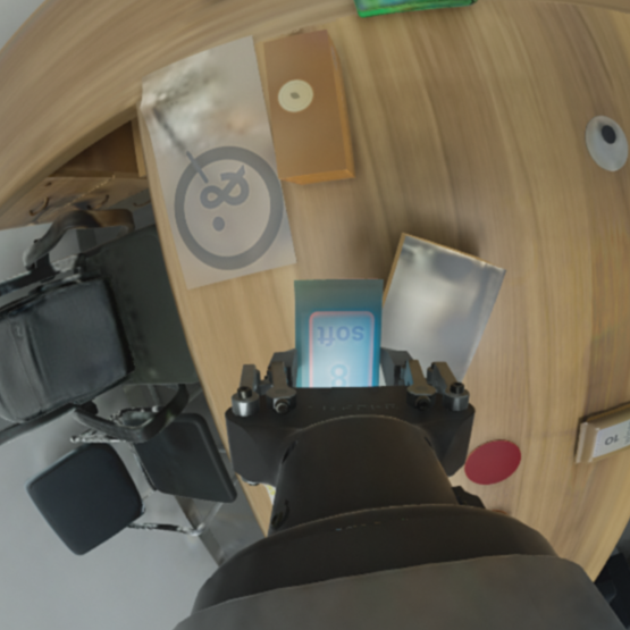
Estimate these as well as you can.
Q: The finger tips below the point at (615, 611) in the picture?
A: No.
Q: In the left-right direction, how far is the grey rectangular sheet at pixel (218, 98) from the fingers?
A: 14.0 cm left.
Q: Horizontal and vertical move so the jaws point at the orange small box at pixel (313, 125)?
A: You'd go 1.8 cm left and 18.7 cm up.
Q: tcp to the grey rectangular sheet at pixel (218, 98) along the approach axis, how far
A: About 17.5 cm, forward only.
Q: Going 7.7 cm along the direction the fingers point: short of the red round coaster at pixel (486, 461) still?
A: Yes
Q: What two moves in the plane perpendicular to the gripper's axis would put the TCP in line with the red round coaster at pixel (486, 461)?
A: Move 22.5 cm right and 21.6 cm down.
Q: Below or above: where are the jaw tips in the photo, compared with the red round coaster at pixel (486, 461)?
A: In the photo, the jaw tips are above the red round coaster at pixel (486, 461).
